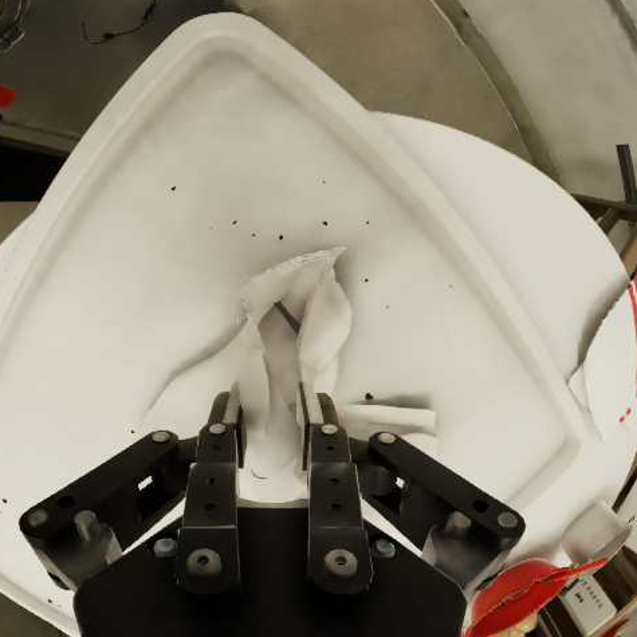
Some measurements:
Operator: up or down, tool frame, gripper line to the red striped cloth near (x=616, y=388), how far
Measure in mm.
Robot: down by 48 millimetres
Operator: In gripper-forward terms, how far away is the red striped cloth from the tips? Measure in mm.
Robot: approximately 54 millimetres
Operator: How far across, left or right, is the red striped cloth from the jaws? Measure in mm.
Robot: right by 327 millimetres
